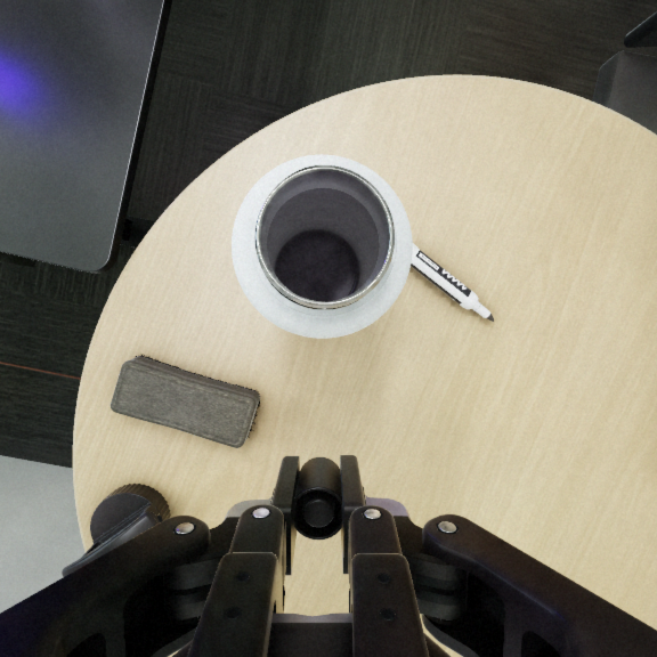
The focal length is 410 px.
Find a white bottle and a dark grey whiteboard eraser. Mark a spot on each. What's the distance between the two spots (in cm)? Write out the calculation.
White bottle: pixel (340, 264), depth ≈ 38.8 cm
Dark grey whiteboard eraser: pixel (220, 411), depth ≈ 37.5 cm
Difference across the image ≈ 17.6 cm
Depth difference = 38.8 - 37.5 = 1.3 cm
Straight-line distance = √(difference across the image² + depth difference²) = √(17.6² + 1.3²) = 17.6 cm
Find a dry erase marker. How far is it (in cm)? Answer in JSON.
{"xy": [424, 268], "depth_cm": 38.5}
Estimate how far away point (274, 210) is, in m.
0.185
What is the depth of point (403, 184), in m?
0.396
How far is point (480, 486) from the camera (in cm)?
42.0
